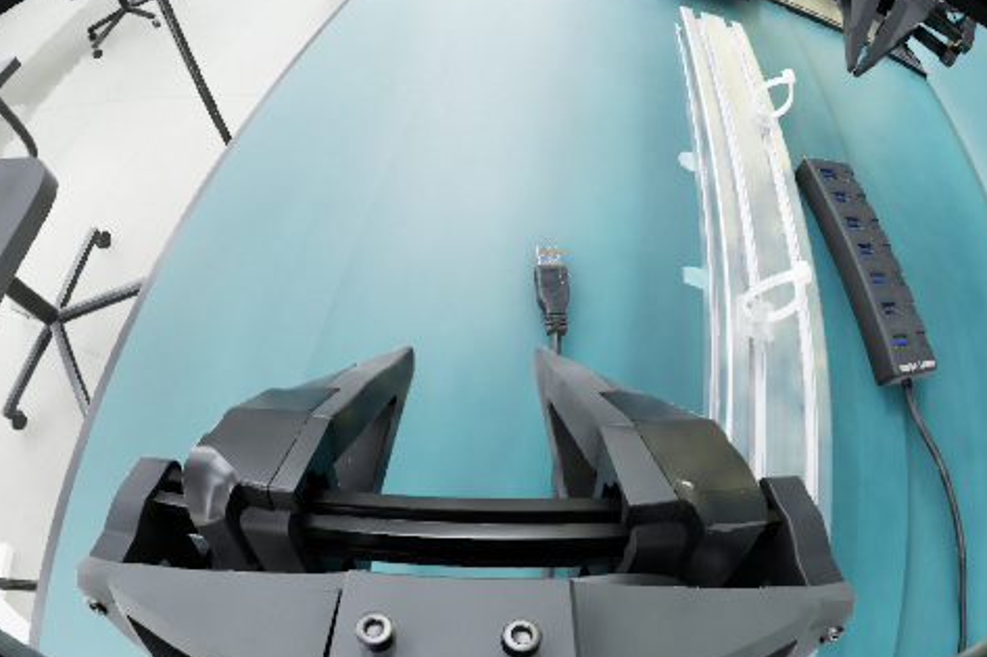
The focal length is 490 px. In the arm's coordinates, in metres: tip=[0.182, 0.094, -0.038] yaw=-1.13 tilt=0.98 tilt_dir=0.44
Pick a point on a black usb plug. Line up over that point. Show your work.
Black usb plug: pixel (551, 282)
Going straight down, the gripper lands at: (474, 411)
Gap right in the picture: about 0.036 m
Gap up in the picture: about 0.063 m
Picture right, in the arm's axes = (cos(yaw), sin(yaw)) = (cos(-1.13), sin(-1.13)) = (0.427, -0.904)
Picture up, in the arm's axes = (-sin(yaw), cos(yaw)) = (0.904, 0.427)
Move = gap right * picture right + gap up * picture up = 0.036 * (0.427, -0.904) + 0.063 * (0.904, 0.427) = (0.072, -0.006) m
Target = tip + move = (0.182, 0.094) + (0.072, -0.006) = (0.254, 0.088) m
Distance to move = sqrt(0.072^2 + (-0.006)^2) = 0.072 m
Already lined up (within 0.02 m)? 0.072 >= 0.02, so no
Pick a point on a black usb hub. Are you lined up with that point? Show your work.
Black usb hub: pixel (858, 247)
Going straight down, the gripper lands at: (474, 411)
Gap right in the picture: about 0.243 m
Gap up in the picture: about 0.098 m
Picture right, in the arm's axes = (cos(yaw), sin(yaw)) = (cos(-1.13), sin(-1.13)) = (0.427, -0.904)
Picture up, in the arm's axes = (-sin(yaw), cos(yaw)) = (0.904, 0.427)
Move = gap right * picture right + gap up * picture up = 0.243 * (0.427, -0.904) + 0.098 * (0.904, 0.427) = (0.192, -0.178) m
Target = tip + move = (0.182, 0.094) + (0.192, -0.178) = (0.374, -0.084) m
Distance to move = sqrt(0.192^2 + (-0.178)^2) = 0.262 m
Lined up (within 0.02 m)? 0.262 >= 0.02, so no
